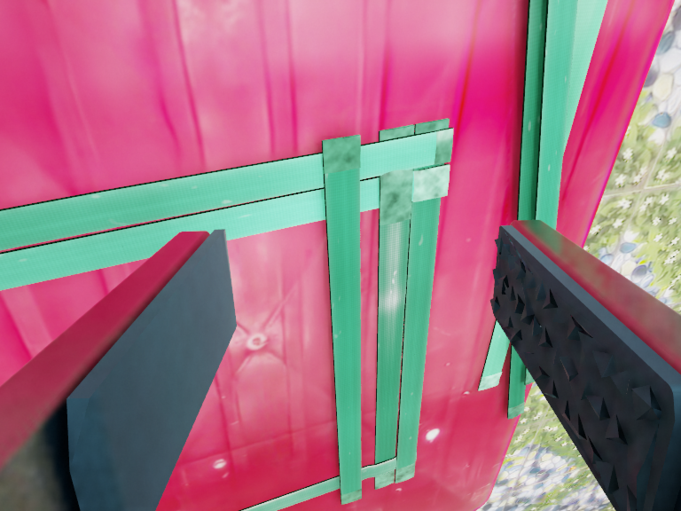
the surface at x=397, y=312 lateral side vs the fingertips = Right.
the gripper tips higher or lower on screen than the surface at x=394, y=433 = Higher.
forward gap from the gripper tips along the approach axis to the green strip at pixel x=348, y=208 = 120 millimetres.
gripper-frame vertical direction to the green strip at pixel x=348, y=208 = Down.
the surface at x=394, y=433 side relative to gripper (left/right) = Right.
